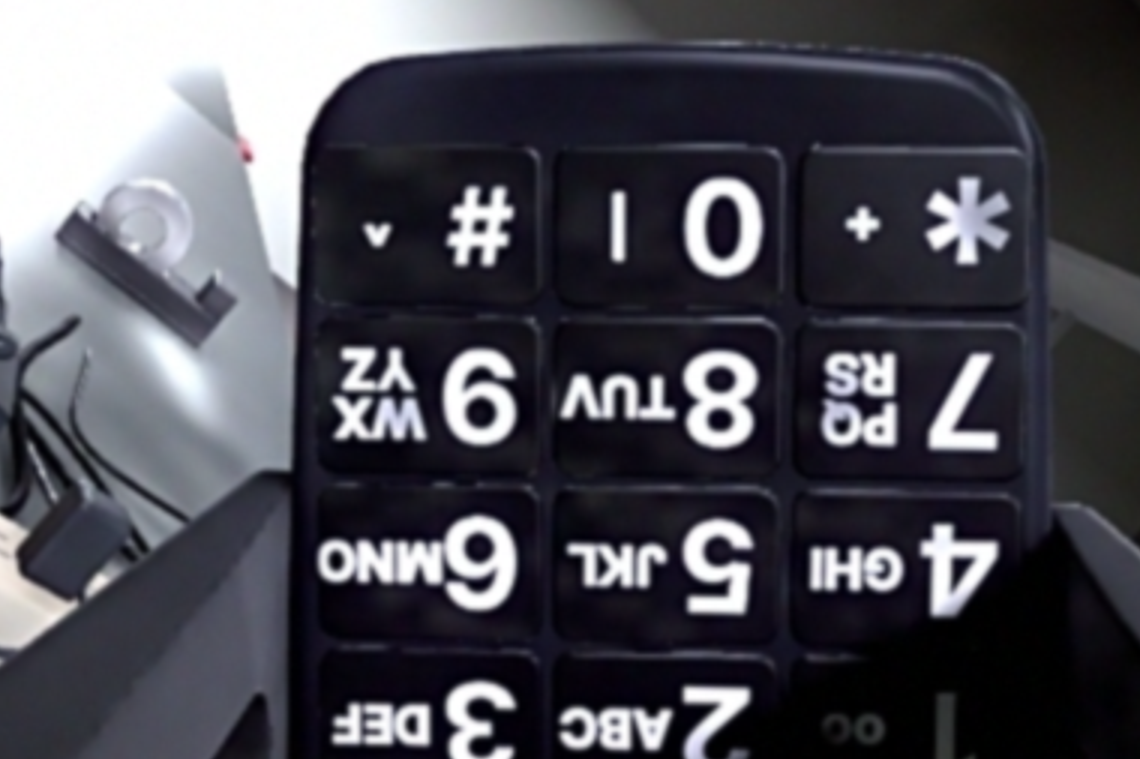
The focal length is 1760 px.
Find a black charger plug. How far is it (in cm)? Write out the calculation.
Pixel: (55, 556)
Endpoints: (36, 584), (112, 498)
Span in pixels = √((112 − 36)² + (584 − 498)²) = 115 px
Physical span ≈ 3.7 cm
Depth = focal length × physical span / span in pixels = 1760 × 3.7 / 115 = 56.6 cm
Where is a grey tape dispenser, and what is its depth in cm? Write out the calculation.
Pixel: (205, 316)
Endpoints: (75, 207), (220, 320)
Span in pixels = √((220 − 75)² + (320 − 207)²) = 184 px
Physical span ≈ 12.1 cm
Depth = focal length × physical span / span in pixels = 1760 × 12.1 / 184 = 115.7 cm
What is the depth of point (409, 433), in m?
0.107
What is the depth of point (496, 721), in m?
0.108
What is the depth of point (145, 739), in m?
0.083
